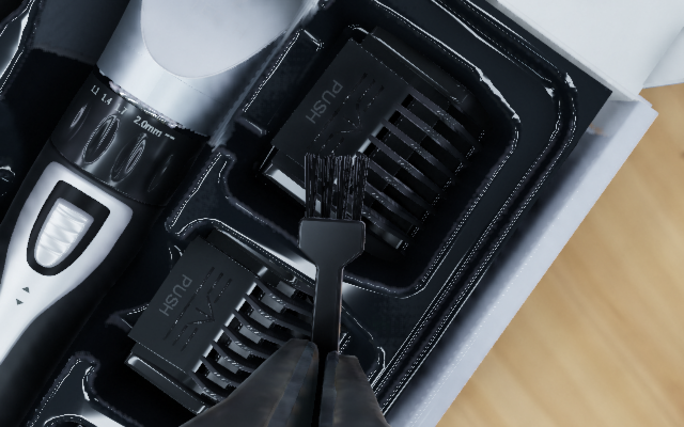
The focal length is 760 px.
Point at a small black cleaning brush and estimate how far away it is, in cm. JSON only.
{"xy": [333, 239], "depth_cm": 14.7}
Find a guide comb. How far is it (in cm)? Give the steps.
Location: (391, 74)
Edge pixels: (309, 90), (447, 193)
Span in the image = sqrt((447 - 309)^2 + (193 - 90)^2) = 172 px
Real span ≈ 4.3 cm
Depth = focal length * real span / span in the image = 760 * 4.3 / 172 = 19.0 cm
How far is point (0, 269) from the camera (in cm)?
18.9
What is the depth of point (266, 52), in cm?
19.2
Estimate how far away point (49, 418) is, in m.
0.19
